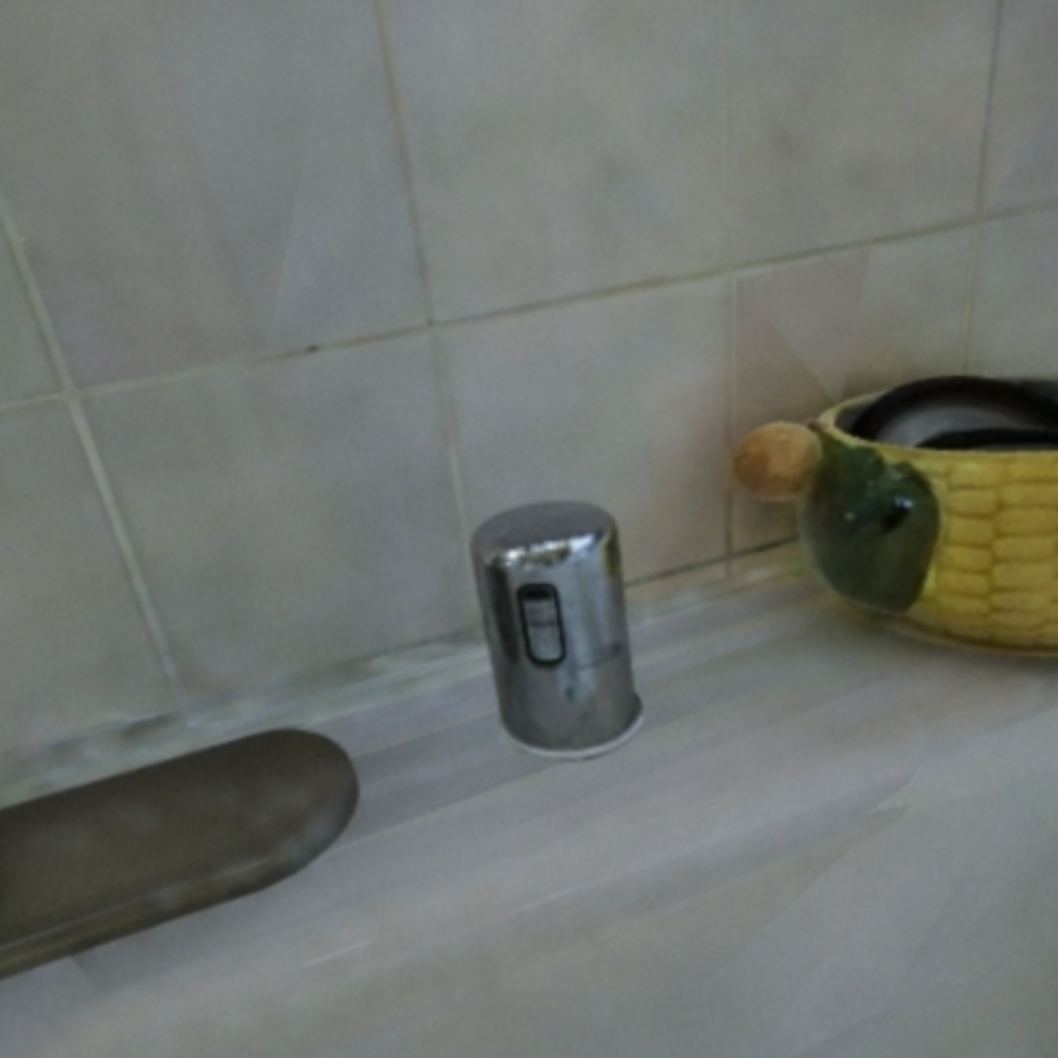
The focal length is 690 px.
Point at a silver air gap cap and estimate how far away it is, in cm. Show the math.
Pixel: (574, 622)
Edges: (538, 504), (577, 761)
Size in pixels = sqrt((577 - 538)**2 + (761 - 504)**2) = 260 px
True size ~ 7.5 cm
Depth = focal length * true size / size in pixels = 690 * 7.5 / 260 = 19.9 cm
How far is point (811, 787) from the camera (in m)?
0.181
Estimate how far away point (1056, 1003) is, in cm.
22.4
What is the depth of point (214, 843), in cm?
18.1
